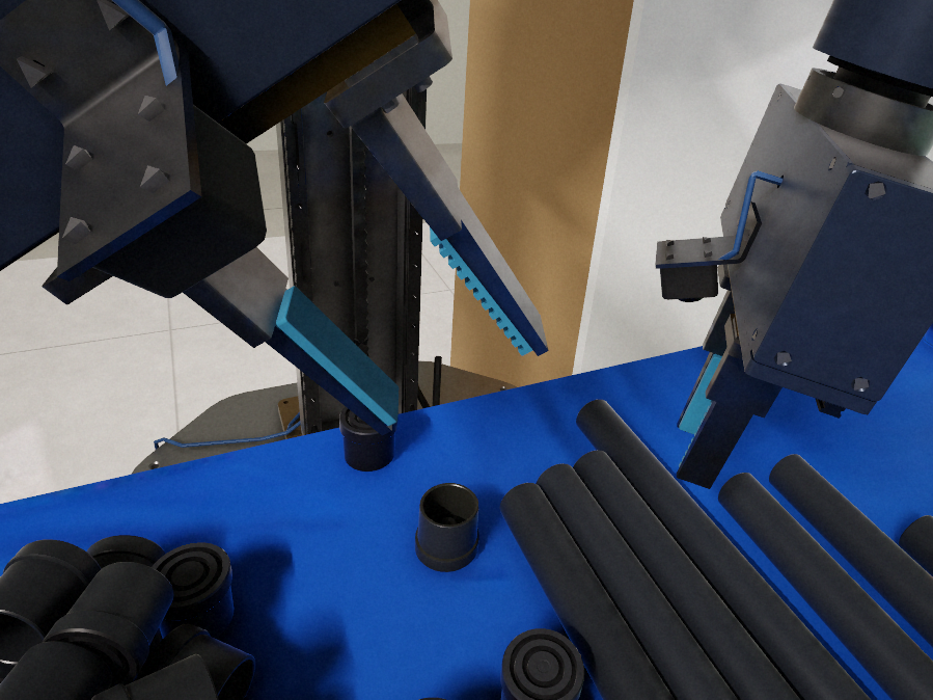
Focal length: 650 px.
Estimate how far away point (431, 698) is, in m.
0.239
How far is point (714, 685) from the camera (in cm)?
26.1
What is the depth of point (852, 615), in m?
0.299
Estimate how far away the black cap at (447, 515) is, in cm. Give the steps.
Actual span: about 4.2 cm
Endpoints: (447, 483), (447, 572)
Span in the image = 572 - 483 = 89 px
Distance from the camera = focal length * actual span / span in the image = 650 * 4.2 / 89 = 30.7 cm
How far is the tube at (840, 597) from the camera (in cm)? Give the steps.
Actual span: about 2.4 cm
Endpoints: (820, 618), (856, 582)
Span in the image = sqrt((856 - 820)^2 + (618 - 582)^2) = 51 px
Distance from the camera = focal length * actual span / span in the image = 650 * 2.4 / 51 = 30.6 cm
